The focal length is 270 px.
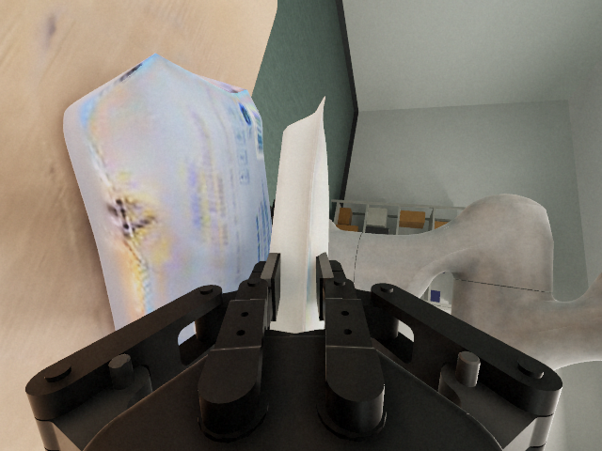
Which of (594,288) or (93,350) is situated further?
(594,288)

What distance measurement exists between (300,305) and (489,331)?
31.2cm

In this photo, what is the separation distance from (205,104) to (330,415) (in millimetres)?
164

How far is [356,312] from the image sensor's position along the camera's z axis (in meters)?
0.083

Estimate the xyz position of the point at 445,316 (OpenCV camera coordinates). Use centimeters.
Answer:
(4.8, 3.0, 8.9)

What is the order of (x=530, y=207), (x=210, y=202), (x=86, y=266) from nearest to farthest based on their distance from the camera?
1. (x=210, y=202)
2. (x=86, y=266)
3. (x=530, y=207)

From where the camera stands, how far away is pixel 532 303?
313mm

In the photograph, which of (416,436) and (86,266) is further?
(86,266)

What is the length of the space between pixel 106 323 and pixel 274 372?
0.203 m

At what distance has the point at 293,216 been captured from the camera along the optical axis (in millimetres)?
151

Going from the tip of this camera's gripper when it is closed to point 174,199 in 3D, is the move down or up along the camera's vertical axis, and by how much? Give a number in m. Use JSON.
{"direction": "up", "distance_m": 0.042}

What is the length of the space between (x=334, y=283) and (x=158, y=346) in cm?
6.7

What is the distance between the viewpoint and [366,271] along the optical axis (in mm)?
384

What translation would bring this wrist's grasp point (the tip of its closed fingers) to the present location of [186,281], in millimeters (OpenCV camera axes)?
(-72, 9, 20)

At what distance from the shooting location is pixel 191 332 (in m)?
0.182

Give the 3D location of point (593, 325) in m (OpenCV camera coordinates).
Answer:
(0.295, 0.101, 0.270)

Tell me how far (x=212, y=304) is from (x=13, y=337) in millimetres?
148

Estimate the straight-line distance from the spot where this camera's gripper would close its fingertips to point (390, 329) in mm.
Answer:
61

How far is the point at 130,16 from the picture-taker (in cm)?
20.2

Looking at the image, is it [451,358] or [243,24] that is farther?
[243,24]

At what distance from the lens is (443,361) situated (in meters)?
0.081

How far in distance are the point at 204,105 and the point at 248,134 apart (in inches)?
1.50

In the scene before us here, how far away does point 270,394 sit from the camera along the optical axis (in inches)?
2.43

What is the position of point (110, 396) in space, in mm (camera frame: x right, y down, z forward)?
(-49, 44, 69)

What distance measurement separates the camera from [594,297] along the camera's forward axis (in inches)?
11.05

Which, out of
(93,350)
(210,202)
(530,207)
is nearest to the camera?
(93,350)

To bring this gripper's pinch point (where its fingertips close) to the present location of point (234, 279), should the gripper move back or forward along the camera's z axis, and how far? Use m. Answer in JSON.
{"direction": "forward", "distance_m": 0.034}
